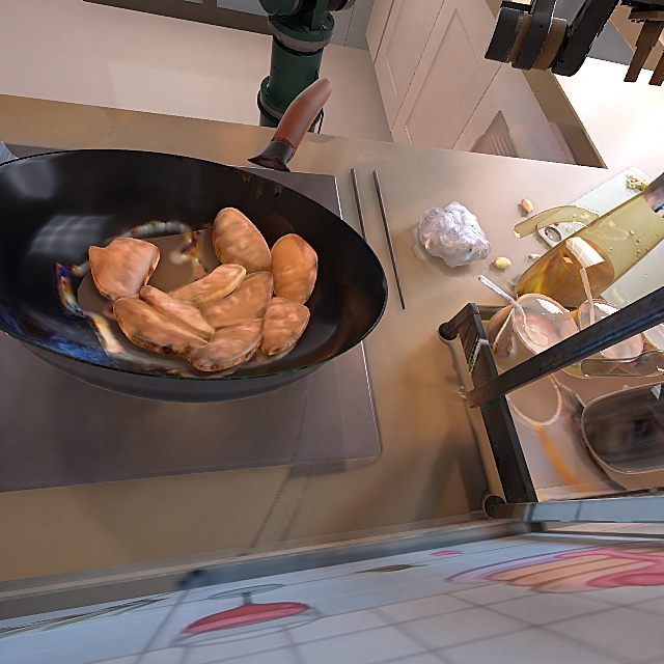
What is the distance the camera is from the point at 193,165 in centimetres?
39.6

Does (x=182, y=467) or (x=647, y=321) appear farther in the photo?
(x=182, y=467)

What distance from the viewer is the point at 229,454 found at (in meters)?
0.37

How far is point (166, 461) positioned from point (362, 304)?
231 millimetres

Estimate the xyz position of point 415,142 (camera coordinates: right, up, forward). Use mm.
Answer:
(353, 801, 1631)

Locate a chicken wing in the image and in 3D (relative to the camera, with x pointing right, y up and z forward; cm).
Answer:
(175,342), at (-12.5, -0.9, 30.8)

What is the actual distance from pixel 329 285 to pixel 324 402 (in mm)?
126

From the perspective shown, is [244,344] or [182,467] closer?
[244,344]

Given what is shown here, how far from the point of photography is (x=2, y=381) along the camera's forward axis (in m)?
0.35

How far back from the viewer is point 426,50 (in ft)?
5.00

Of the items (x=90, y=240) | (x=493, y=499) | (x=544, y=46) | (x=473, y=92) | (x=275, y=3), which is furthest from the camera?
(x=473, y=92)

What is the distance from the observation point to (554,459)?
0.42 meters

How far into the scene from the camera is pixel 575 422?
450 millimetres

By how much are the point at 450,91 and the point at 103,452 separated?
1.53 m

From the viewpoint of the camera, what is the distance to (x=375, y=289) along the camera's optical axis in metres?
0.33

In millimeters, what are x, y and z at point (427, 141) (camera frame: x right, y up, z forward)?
(380, 754, 1527)

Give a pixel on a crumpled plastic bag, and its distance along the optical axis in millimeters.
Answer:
(449,224), 526 millimeters

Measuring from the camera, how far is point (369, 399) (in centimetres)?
42.8

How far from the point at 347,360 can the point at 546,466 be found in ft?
0.80
